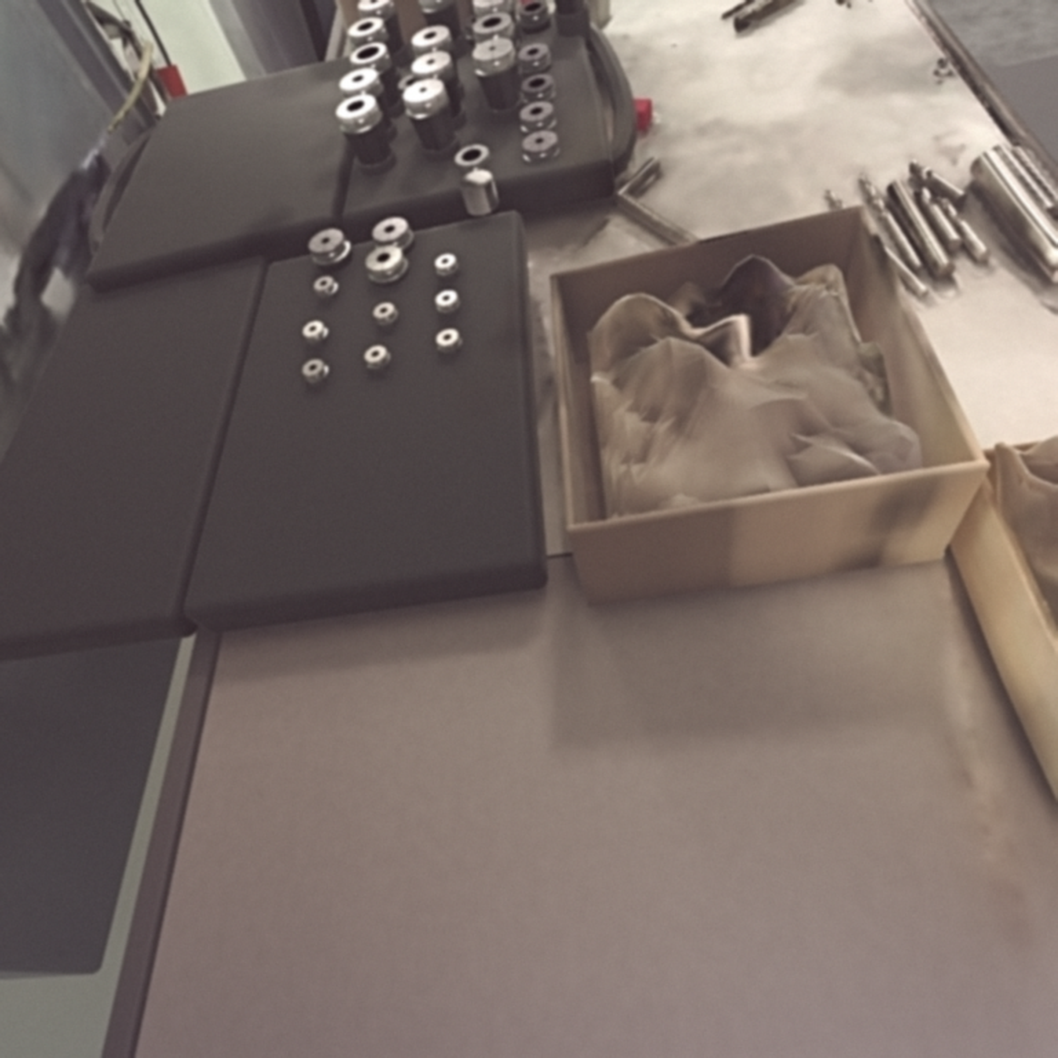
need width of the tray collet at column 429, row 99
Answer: around 2.8 cm
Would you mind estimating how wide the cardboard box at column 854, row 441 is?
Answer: around 15.9 cm
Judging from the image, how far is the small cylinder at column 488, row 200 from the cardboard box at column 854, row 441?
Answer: around 29.4 cm
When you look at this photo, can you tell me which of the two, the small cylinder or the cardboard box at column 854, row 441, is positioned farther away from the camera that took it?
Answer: the small cylinder
